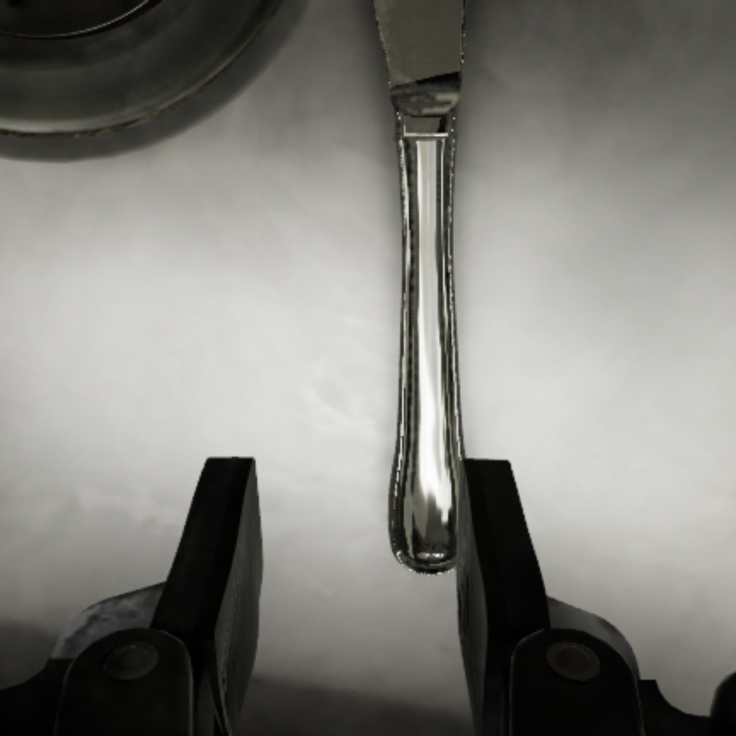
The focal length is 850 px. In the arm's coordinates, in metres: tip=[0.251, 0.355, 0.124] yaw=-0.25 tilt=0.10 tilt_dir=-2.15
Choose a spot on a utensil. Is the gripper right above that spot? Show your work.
Utensil: at (416, 57)
Where the gripper would land: (374, 314)
Error right in the picture ≈ 0.008 m
Error up in the picture ≈ 0.055 m
Picture right, in the arm's axes = (cos(yaw), sin(yaw)) = (cos(-0.25), sin(-0.25)) = (0.969, -0.247)
Picture up, in the arm's axes = (-sin(yaw), cos(yaw)) = (0.247, 0.969)
Move = error right × picture right + error up × picture up = 0.008 × (0.969, -0.247) + 0.055 × (0.247, 0.969) = (0.021, 0.051) m
Goal = tip + move = (0.251, 0.355) + (0.021, 0.051) = (0.272, 0.406) m
Distance to move = √(0.021² + 0.051²) = 0.055 m
Lined up (within 0.02 m)? 0.055 ≥ 0.02, so no
